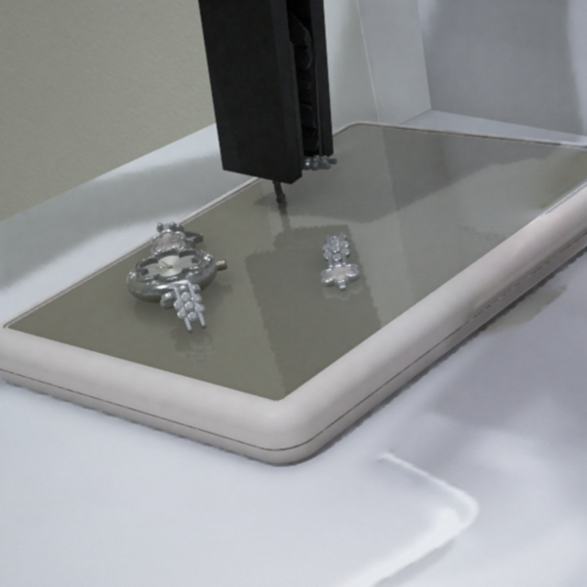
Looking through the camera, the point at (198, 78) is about 0.83 m away.
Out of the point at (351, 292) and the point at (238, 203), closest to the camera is the point at (351, 292).
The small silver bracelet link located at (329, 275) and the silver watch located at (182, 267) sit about 0.05 m from each other.
